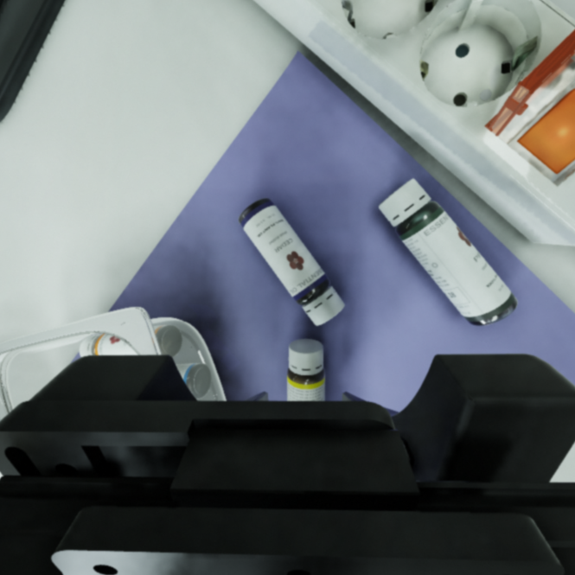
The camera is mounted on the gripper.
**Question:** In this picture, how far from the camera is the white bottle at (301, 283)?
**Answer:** Around 5.7 inches

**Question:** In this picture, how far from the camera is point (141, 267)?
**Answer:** Around 8.0 inches

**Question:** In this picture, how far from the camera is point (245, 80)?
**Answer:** Around 6.0 inches

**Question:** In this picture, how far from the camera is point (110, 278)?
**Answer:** Around 8.6 inches

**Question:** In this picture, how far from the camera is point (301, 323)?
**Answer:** Around 6.9 inches

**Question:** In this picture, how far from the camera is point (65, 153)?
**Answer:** Around 8.0 inches

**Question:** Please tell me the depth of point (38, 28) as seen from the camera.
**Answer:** Around 7.1 inches

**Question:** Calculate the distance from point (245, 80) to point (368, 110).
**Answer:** Around 3.1 inches

